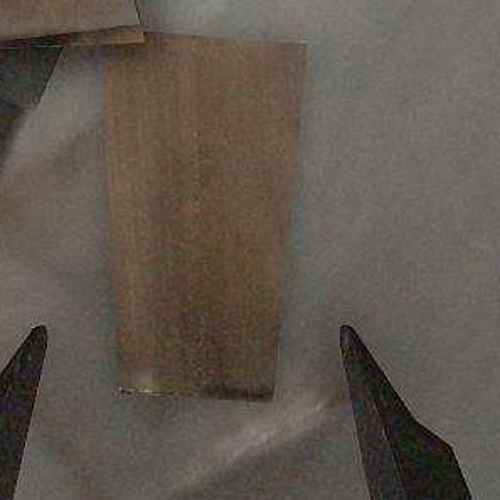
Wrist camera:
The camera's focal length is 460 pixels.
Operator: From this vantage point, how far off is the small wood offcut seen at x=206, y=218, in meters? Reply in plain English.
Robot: From the lens, the small wood offcut seen at x=206, y=218 is about 0.141m away.
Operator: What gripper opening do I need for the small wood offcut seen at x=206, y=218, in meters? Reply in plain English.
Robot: The real width of the small wood offcut seen at x=206, y=218 is roughly 0.056m.
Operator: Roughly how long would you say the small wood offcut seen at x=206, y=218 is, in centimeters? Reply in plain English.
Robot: Taking its longest dimension, the small wood offcut seen at x=206, y=218 measures about 11.5cm.
